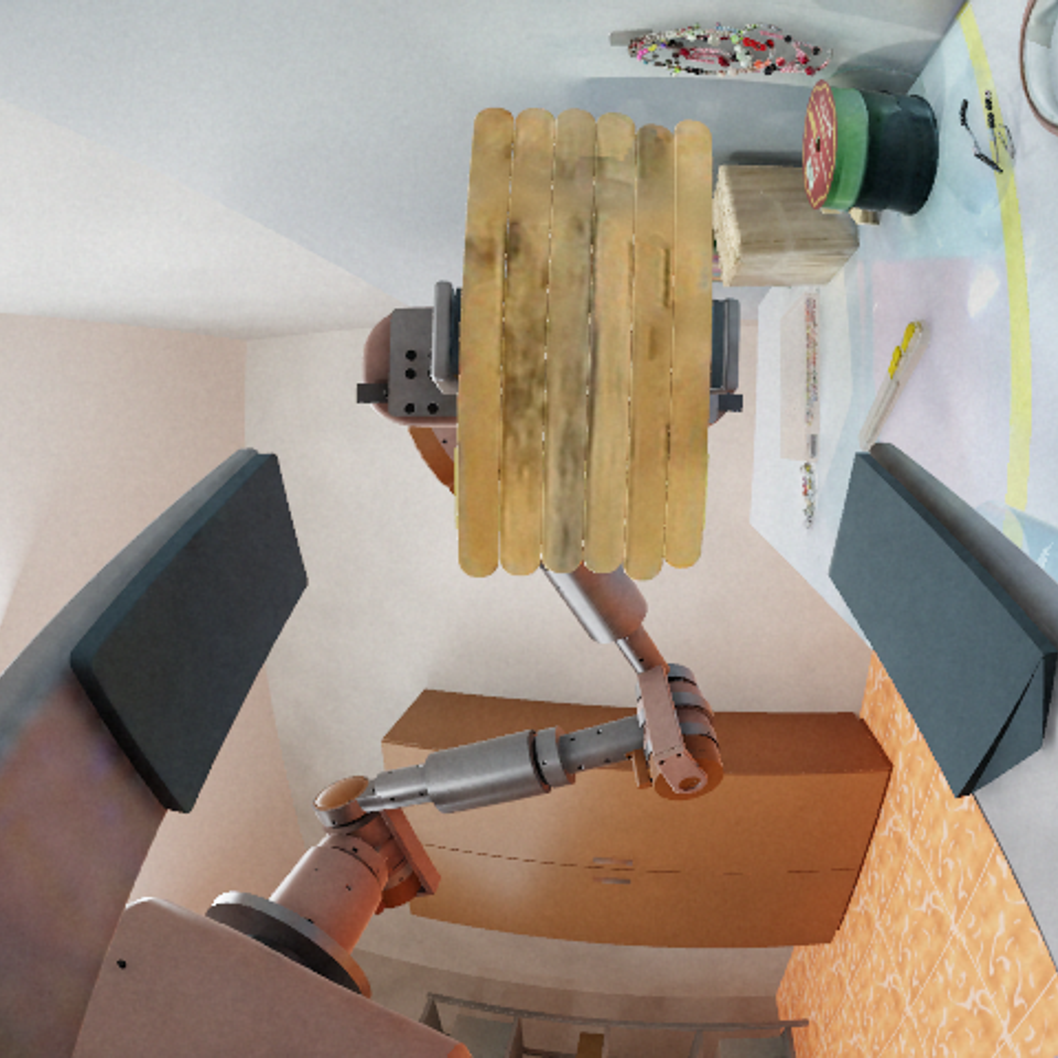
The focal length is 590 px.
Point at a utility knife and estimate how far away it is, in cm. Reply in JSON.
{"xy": [900, 369], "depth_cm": 34.9}
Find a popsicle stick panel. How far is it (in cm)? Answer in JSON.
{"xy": [607, 486], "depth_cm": 13.6}
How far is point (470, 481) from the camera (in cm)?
13.1
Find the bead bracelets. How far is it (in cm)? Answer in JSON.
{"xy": [675, 47], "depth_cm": 27.9}
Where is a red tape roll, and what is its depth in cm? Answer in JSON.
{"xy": [1032, 38], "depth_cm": 13.8}
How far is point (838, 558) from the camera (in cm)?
8.1
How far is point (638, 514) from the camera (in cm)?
13.8
